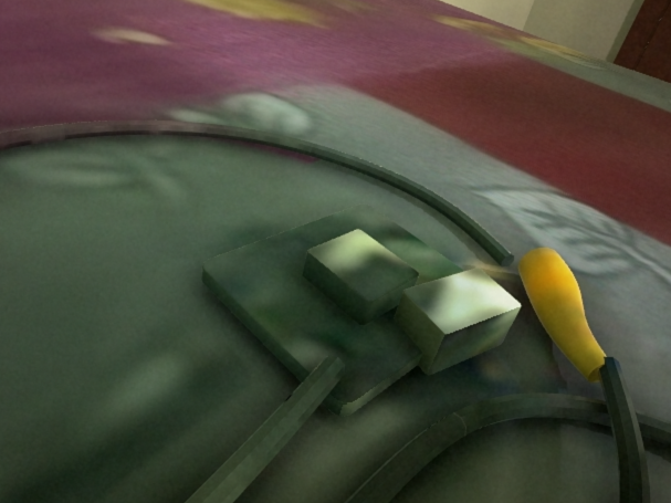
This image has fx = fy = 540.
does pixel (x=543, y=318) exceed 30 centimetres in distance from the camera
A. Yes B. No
B
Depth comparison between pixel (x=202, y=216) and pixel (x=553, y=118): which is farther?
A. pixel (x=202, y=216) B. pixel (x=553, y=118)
B
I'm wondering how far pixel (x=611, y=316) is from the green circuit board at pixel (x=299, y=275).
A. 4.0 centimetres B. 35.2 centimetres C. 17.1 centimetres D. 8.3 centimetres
D
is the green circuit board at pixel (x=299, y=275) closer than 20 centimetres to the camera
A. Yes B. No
A
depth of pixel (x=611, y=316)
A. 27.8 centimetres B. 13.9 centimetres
B
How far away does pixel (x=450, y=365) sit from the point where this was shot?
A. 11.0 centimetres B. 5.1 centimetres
A
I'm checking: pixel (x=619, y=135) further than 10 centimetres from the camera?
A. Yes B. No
A
